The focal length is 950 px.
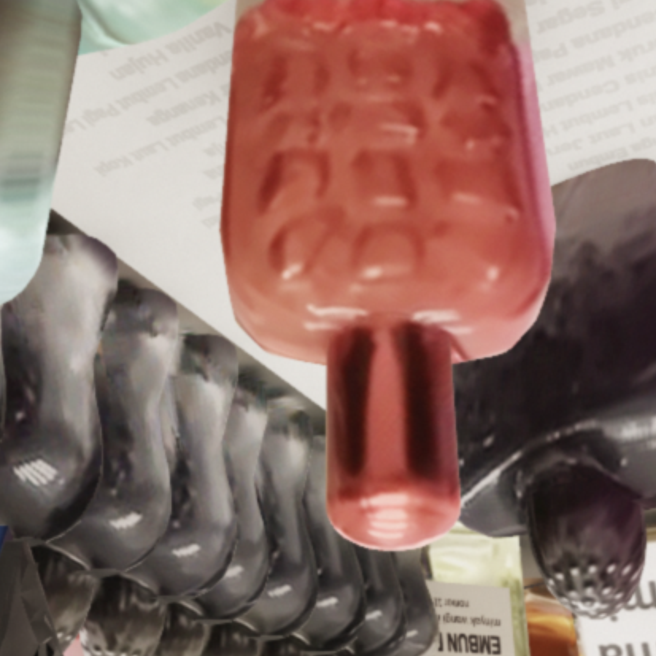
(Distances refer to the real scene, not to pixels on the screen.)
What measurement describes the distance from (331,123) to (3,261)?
10.0cm

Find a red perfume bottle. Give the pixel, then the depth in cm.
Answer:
(388, 275), 15.9 cm

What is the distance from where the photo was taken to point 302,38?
18.4 centimetres

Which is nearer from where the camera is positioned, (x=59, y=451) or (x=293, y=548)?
(x=59, y=451)

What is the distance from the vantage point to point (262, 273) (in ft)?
0.526

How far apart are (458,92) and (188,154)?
0.088 m

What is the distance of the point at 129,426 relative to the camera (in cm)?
27.6

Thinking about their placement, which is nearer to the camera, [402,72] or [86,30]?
[86,30]

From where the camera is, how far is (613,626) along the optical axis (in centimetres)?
51.1

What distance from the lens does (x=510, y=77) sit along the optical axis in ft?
0.587

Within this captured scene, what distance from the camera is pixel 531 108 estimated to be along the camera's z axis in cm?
17.6

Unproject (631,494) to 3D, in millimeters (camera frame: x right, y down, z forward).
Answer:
(67, 37, 211)

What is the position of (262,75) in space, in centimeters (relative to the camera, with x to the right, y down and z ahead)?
(-1.2, -4.8, 18.0)

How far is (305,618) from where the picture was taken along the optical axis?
346 mm

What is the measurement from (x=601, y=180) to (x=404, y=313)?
0.107 meters

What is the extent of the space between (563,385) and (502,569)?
25.8 cm

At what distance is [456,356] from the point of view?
170mm

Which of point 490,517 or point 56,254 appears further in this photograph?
point 56,254
